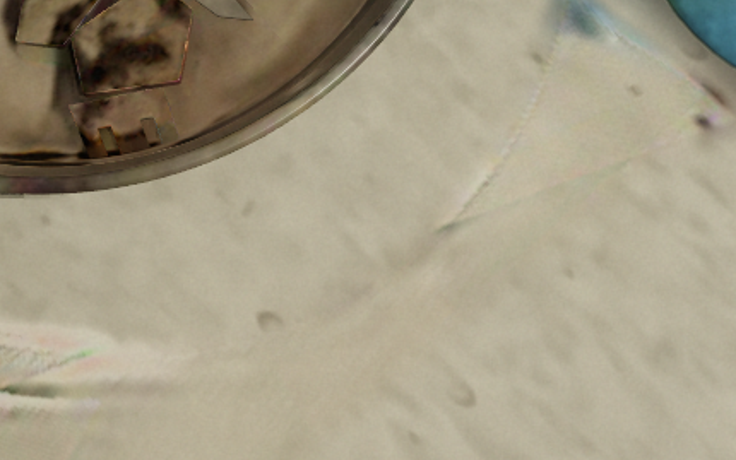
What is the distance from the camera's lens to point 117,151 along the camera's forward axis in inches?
31.58

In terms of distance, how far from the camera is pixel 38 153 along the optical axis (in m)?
0.803

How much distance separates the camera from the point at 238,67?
807mm

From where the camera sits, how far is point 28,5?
2.652 ft

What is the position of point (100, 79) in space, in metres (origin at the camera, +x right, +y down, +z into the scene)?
(-0.075, -0.042, 0.803)

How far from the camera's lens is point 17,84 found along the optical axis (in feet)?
2.649

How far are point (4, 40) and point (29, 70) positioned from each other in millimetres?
12

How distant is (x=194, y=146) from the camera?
2.573 feet

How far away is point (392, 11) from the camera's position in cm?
78.6

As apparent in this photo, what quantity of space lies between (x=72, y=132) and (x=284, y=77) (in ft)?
0.202

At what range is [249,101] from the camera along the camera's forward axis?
804 mm

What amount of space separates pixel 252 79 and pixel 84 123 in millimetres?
49

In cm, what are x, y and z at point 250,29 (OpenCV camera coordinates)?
(-3.3, -5.7, 80.9)
